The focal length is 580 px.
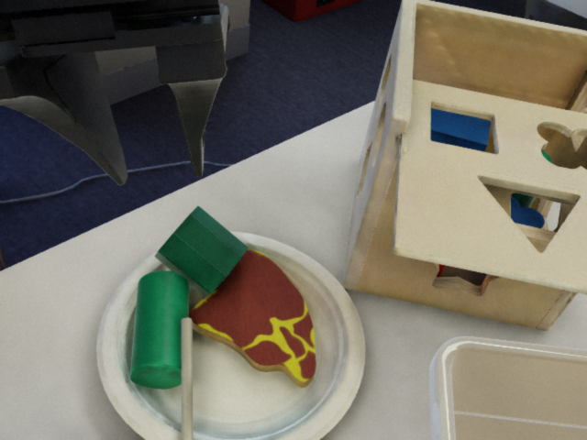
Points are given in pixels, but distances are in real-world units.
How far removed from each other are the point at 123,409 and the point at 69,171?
4.295 ft

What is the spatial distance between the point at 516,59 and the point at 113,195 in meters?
1.22

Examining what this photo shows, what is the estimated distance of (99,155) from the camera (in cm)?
25.9

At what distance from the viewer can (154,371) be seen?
0.30 m

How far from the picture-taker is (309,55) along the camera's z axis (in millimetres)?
2019

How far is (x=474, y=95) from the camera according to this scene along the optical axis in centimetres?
32.6

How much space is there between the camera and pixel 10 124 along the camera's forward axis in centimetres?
159.0

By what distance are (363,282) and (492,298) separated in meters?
0.08

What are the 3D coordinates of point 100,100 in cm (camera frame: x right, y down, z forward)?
(-8.9, -5.5, 26.8)

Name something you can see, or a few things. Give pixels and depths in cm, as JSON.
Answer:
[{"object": "green cylindrical block", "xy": [169, 292], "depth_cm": 32.8}, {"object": "wooden stick", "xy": [188, 375], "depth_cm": 30.2}, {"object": "green eight-sided block", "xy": [212, 248], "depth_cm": 34.0}, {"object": "toy steak", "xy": [259, 319], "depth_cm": 34.6}]

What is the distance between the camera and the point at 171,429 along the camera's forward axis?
29.1 cm

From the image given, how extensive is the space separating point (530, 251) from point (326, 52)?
189.6 cm

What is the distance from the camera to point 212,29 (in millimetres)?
175

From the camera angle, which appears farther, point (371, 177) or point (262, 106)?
point (262, 106)

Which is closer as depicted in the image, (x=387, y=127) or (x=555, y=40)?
(x=387, y=127)

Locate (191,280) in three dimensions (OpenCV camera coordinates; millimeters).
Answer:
(-60, 35, 345)

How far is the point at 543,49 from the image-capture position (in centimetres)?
38.2

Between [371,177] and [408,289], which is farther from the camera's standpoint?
[408,289]
